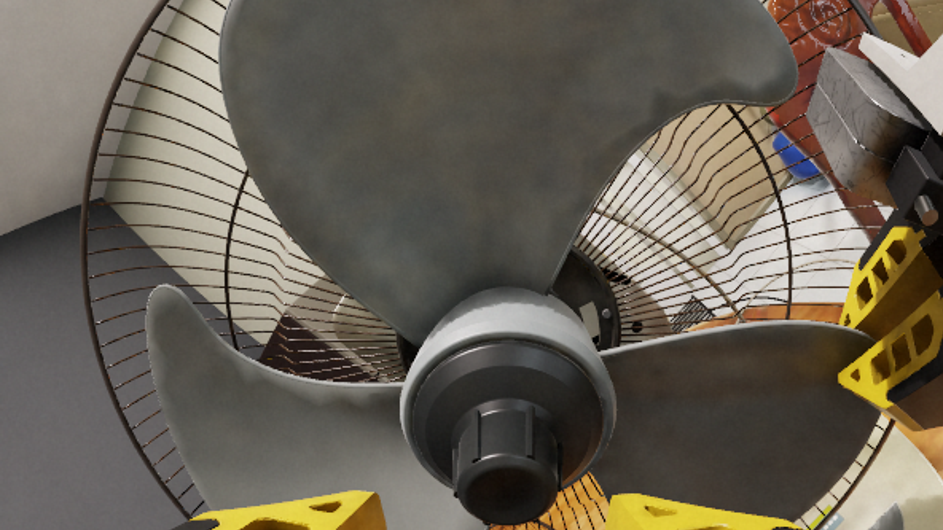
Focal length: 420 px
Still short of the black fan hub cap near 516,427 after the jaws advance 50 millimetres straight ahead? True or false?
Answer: false
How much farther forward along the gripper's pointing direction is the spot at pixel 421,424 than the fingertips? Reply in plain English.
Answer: Looking down the gripper's axis, the fingertips are behind the spot at pixel 421,424 by 36 millimetres.
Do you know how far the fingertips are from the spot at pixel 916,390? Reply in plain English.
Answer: The distance separating the spot at pixel 916,390 from the fingertips is 128 millimetres.
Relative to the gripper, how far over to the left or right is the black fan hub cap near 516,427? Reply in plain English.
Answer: The left-right offset of the black fan hub cap near 516,427 with respect to the end effector is 5 millimetres right.
